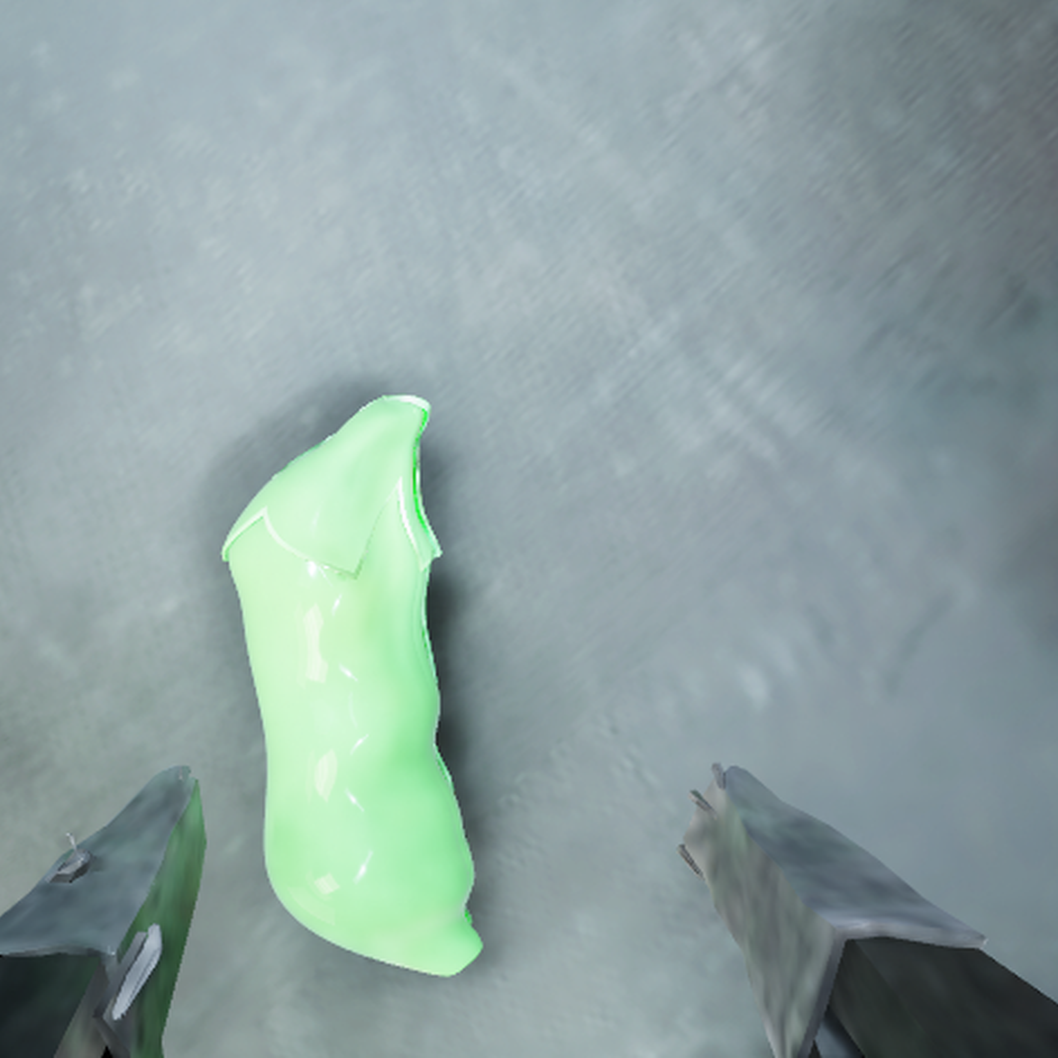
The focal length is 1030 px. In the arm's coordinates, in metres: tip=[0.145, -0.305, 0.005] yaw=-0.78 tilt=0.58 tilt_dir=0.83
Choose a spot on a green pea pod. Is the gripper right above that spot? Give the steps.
Green pea pod: pixel (367, 546)
Where the gripper would land: (432, 701)
Offset right in the image ≈ -0.010 m
Offset up in the image ≈ 0.024 m
Image right, in the arm's axes = (cos(yaw), sin(yaw)) = (cos(-0.78), sin(-0.78)) = (0.711, -0.703)
Image up, in the arm's axes = (-sin(yaw), cos(yaw)) = (0.703, 0.711)
Move = offset right * image right + offset up * image up = -0.010 * (0.711, -0.703) + 0.024 * (0.703, 0.711) = (0.010, 0.024) m
Target = tip + move = (0.145, -0.305) + (0.010, 0.024) = (0.155, -0.281) m
Distance to move = sqrt(0.010^2 + 0.024^2) = 0.026 m
Lined up (within 0.02 m)? 0.026 >= 0.02, so no
